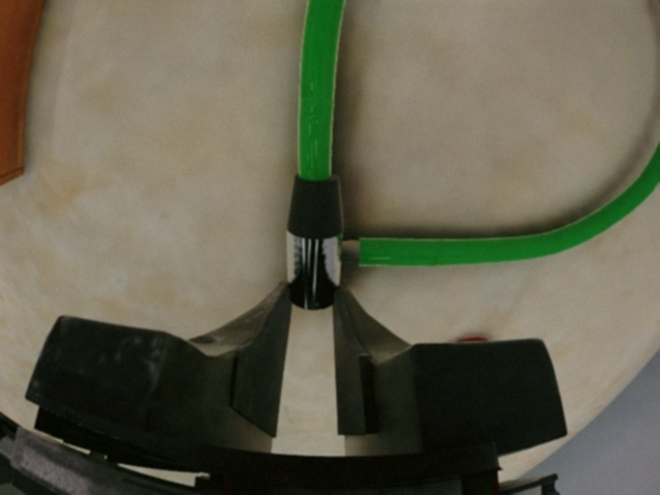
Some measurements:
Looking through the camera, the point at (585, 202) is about 0.136 m away.
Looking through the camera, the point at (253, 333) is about 0.084 m away.
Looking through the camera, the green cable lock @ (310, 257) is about 0.122 m away.
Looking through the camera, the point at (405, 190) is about 0.134 m away.
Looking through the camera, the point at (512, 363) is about 0.034 m away.
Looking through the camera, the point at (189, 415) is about 0.039 m away.
